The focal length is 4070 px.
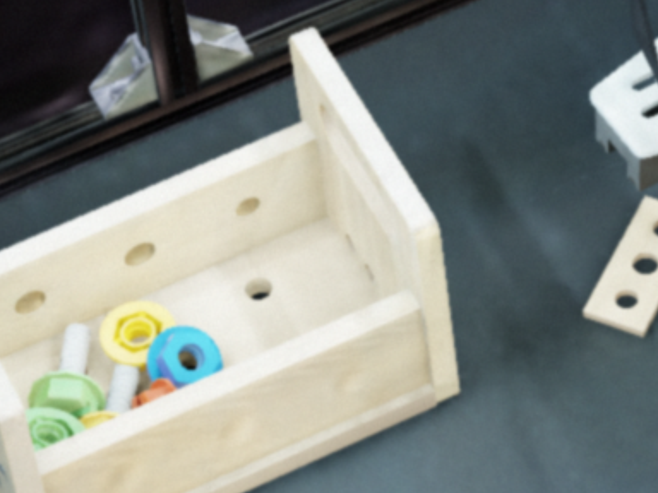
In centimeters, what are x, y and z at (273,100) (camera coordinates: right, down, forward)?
(-2.6, -6.9, 192.5)

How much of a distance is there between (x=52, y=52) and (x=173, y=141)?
0.077 m

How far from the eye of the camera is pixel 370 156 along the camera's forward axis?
5.699ft

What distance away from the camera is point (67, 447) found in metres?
1.731

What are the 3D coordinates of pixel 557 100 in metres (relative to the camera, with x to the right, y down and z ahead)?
(0.107, -0.069, 1.910)

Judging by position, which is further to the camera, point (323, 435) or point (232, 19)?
point (232, 19)

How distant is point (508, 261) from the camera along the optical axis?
1.857m

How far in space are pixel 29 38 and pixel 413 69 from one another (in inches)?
7.41

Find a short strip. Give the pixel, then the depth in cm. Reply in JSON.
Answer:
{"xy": [633, 245], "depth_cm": 185.0}

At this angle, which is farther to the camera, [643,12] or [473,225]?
[473,225]

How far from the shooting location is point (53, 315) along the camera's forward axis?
182.8cm

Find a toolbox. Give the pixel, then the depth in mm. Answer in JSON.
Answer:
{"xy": [369, 338], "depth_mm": 1758}

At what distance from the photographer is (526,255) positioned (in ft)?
6.095

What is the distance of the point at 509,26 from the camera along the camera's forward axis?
193.9cm

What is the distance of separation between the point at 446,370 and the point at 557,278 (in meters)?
0.085

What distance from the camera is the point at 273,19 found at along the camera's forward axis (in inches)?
76.42

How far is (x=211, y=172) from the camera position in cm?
181.2

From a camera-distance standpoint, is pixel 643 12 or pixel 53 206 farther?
pixel 53 206

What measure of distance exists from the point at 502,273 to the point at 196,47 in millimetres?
179
